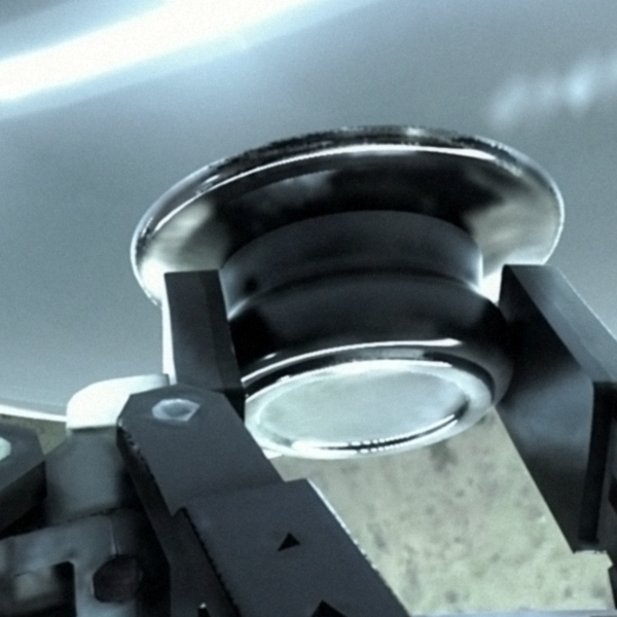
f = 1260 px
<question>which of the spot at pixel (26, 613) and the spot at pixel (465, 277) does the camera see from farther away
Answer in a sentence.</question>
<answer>The spot at pixel (465, 277) is the more distant one.</answer>
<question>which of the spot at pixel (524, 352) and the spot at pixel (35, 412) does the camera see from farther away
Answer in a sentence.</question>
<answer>The spot at pixel (35, 412) is the more distant one.</answer>
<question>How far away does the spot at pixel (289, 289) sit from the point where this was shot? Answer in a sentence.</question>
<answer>It's roughly 6.2 in from the lens.</answer>
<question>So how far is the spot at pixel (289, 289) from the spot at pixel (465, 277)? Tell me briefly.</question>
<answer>Roughly 1.0 in in a straight line.</answer>
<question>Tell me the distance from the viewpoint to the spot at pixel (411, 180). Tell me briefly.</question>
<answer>6.3 in, roughly.</answer>
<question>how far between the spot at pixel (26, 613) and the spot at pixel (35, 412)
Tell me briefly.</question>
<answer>Close to 6.6 in.</answer>
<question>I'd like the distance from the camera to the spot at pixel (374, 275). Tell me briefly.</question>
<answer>About 6.2 in from the camera.</answer>
